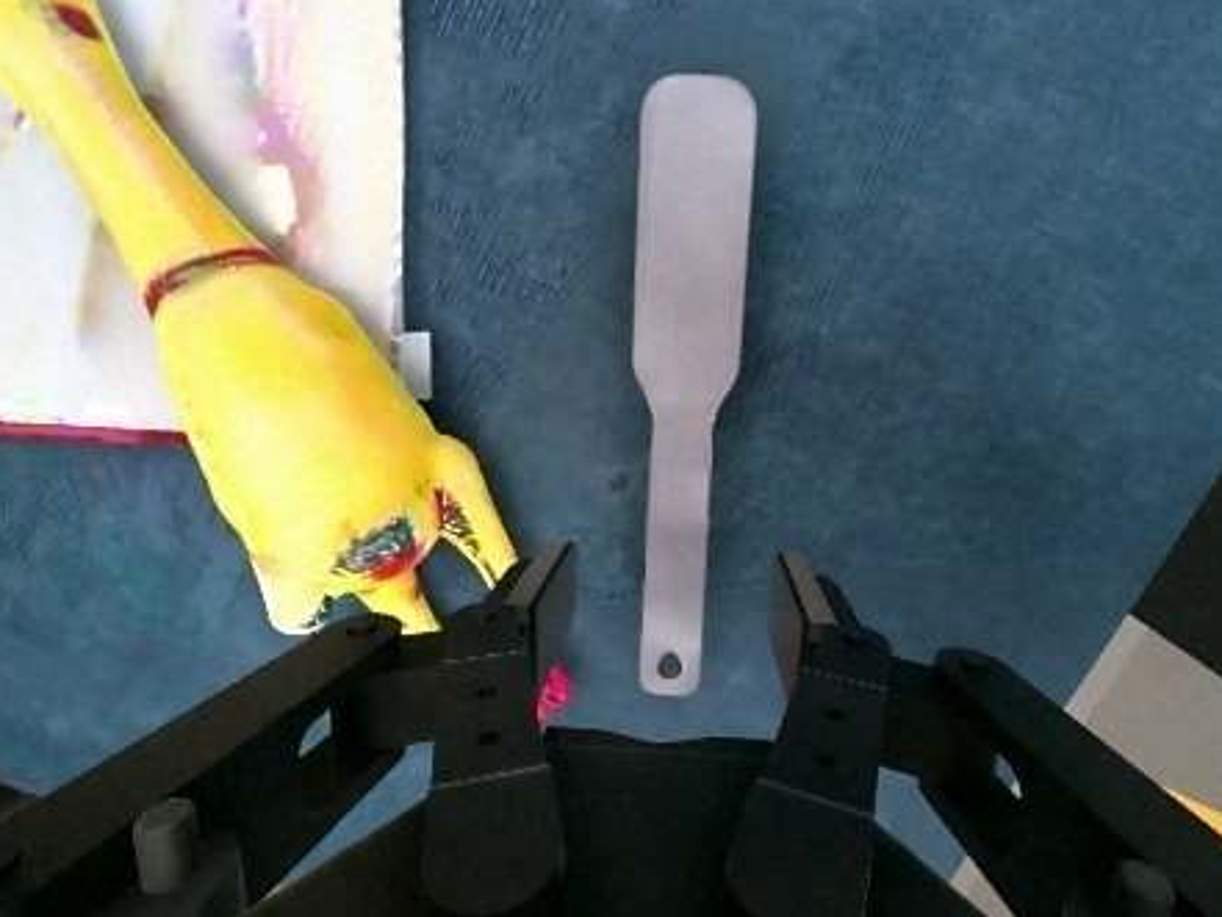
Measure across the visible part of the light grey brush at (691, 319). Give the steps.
Real size ~ 21.0 cm
Opposite edges: (679, 694), (699, 75)
Size in the image = sqrt((699 - 679)**2 + (694 - 75)**2) = 619 px
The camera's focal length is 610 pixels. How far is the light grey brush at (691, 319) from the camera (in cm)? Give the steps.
Distance from the camera = focal length * real size / size in the image = 610 * 21.0 / 619 = 20.7 cm
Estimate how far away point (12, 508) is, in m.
0.256
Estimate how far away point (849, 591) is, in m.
0.255
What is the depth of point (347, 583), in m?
0.201
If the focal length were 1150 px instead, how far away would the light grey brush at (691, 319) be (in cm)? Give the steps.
Distance from the camera = focal length * real size / size in the image = 1150 * 21.0 / 619 = 39.0 cm
